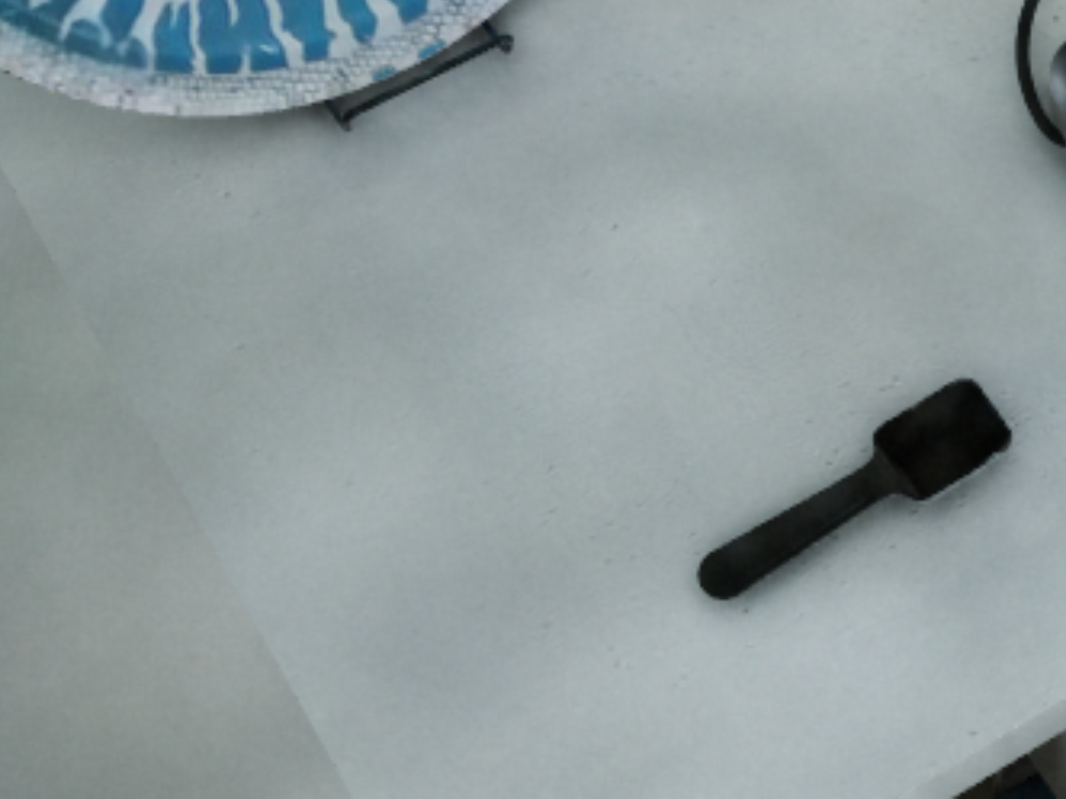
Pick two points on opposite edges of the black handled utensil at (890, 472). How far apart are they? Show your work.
Actual size ~ 15.1 cm
Edge pixels: (703, 588), (995, 408)
Size in the image = sqrt((995 - 703)**2 + (588 - 408)**2) = 343 px
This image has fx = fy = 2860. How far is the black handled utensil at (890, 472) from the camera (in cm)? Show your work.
Distance = focal length * actual size / size in the image = 2860 * 15.1 / 343 = 125.9 cm
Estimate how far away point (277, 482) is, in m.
1.284
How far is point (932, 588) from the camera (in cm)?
124.3
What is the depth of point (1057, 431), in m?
1.283
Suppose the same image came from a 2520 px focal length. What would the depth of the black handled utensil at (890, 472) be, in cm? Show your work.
Distance = focal length * actual size / size in the image = 2520 * 15.1 / 343 = 110.9 cm
